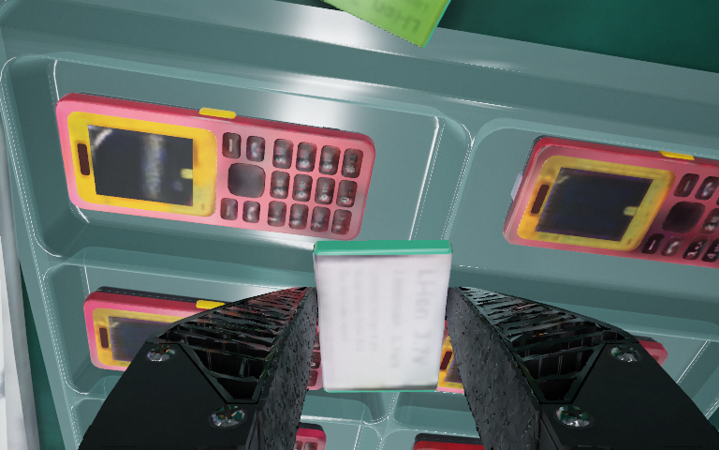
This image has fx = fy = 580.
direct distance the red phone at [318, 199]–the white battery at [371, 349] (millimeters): 86
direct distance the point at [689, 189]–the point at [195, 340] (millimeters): 206
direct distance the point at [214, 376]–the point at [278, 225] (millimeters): 148
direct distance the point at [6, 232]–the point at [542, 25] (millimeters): 237
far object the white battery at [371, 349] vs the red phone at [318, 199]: red phone
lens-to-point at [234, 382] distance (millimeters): 95
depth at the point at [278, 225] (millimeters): 241
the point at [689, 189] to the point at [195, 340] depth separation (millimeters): 120
